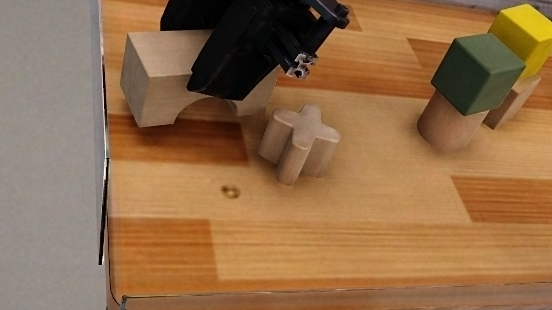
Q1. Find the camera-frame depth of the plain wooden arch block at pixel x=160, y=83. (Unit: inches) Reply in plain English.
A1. Estimated at 10.5 inches.

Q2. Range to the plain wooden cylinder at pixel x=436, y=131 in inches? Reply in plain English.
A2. About 13.4 inches.

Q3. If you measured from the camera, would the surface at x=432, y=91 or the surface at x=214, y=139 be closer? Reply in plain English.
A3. The nearer one is the surface at x=214, y=139.

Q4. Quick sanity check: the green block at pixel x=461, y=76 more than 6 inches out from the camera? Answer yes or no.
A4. Yes.

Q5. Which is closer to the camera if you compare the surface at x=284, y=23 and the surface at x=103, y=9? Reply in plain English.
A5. The nearer one is the surface at x=284, y=23.

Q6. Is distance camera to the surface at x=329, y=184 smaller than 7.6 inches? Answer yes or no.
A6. No.

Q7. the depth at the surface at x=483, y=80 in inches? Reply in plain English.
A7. 12.1 inches, roughly.

